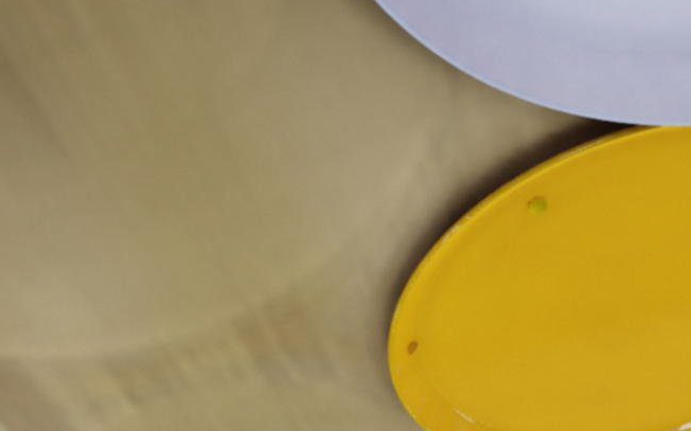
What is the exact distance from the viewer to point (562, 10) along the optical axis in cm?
25.7

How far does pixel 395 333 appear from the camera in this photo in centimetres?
31.9

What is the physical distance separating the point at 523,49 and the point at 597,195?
67 mm

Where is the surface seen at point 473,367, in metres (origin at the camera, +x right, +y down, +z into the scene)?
(0.047, 0.057, 0.349)

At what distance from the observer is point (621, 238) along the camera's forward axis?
12.36 inches

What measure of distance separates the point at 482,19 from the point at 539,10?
0.02 metres

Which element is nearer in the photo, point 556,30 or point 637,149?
point 556,30

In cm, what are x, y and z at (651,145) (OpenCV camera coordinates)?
(9.0, -2.0, 29.0)

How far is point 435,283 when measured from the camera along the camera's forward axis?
317 mm

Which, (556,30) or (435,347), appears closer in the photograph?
(556,30)

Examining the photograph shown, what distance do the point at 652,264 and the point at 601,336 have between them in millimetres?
36

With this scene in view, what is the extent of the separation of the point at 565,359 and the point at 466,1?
6.27 inches

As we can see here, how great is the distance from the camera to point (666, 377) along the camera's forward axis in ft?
1.20

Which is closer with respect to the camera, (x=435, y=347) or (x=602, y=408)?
(x=435, y=347)

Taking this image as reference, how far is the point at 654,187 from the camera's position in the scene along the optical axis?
301mm

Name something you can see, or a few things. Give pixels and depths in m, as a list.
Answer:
- yellow orange plate (590, 345): 0.348 m

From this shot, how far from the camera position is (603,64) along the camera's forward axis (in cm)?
26.3

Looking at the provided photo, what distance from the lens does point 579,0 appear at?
0.26m
